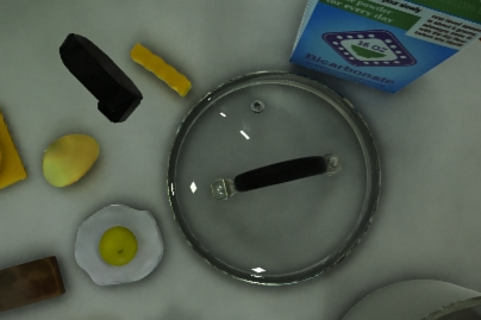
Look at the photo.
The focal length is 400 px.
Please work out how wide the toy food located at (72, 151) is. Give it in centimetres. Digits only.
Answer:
3.3
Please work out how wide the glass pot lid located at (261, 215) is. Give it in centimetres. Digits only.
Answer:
16.8
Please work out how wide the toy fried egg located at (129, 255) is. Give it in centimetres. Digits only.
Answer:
7.0
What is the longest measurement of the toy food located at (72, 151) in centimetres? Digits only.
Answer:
5.0
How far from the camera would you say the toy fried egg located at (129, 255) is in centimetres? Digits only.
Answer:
31.9
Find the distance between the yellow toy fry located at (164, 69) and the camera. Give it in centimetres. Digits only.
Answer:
31.7
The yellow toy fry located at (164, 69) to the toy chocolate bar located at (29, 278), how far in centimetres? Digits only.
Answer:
19.7
